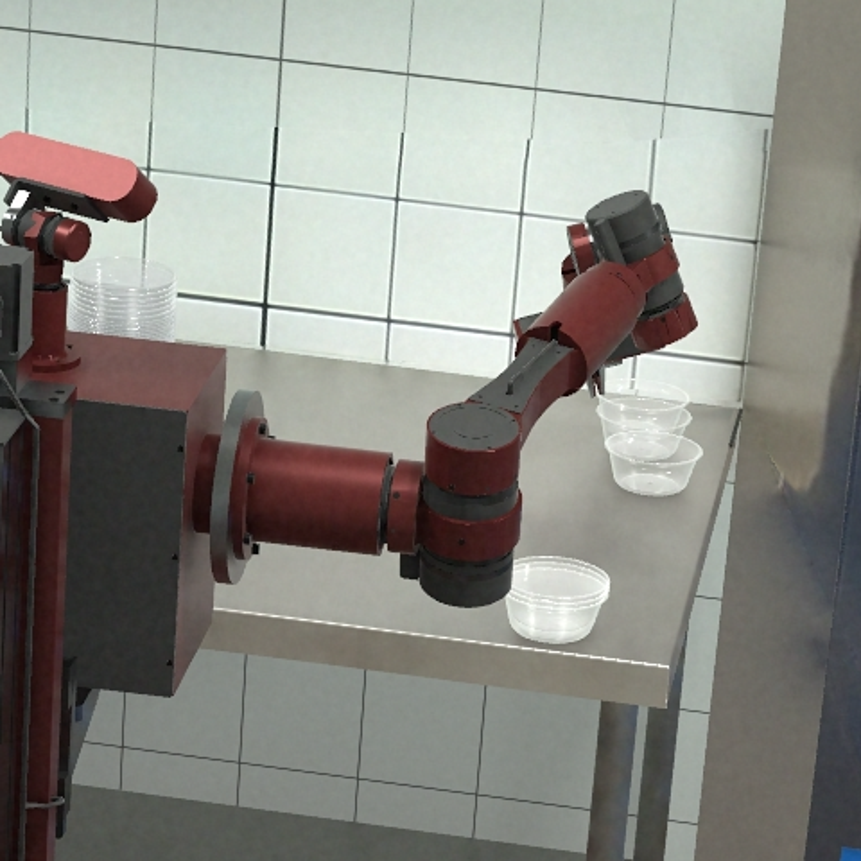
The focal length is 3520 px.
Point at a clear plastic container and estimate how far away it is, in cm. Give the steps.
Position in the image: (131, 277)
Endpoints: (71, 275), (177, 275)
Size in pixels = 177 − 71 = 106 px
Real size ≈ 10.7 cm
Distance = focal length × real size / size in pixels = 3520 × 10.7 / 106 = 355.3 cm
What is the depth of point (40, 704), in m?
3.018
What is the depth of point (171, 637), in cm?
311.4
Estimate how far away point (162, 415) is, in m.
3.046
